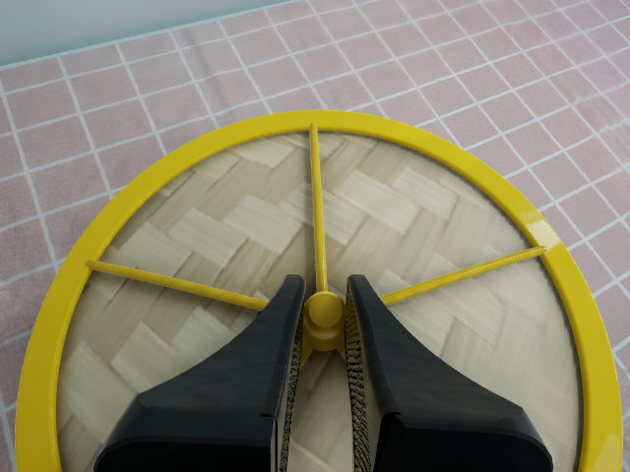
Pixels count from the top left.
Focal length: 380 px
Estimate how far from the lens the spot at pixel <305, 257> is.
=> ~142 mm
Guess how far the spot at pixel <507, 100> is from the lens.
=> ~373 mm
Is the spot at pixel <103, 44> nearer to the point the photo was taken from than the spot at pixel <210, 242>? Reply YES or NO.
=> NO
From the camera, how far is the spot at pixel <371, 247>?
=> ~145 mm
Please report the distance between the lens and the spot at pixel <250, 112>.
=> ~326 mm
